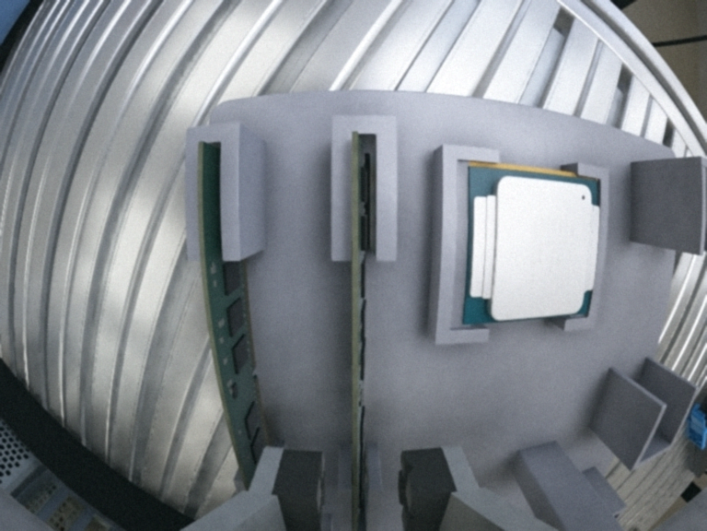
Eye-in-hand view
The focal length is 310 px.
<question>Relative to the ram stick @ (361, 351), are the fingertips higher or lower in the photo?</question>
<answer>lower</answer>
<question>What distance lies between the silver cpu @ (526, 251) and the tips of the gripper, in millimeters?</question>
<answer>76 millimeters</answer>
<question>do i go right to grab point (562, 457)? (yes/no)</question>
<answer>yes</answer>
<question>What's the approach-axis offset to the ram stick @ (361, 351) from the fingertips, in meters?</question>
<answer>0.016 meters</answer>
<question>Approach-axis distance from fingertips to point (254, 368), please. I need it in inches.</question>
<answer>1.3 inches</answer>
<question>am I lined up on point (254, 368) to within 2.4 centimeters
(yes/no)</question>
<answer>no</answer>
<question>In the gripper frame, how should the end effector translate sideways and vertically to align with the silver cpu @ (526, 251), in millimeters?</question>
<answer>49 millimeters right and 53 millimeters up</answer>
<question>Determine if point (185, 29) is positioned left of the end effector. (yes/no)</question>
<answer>yes</answer>
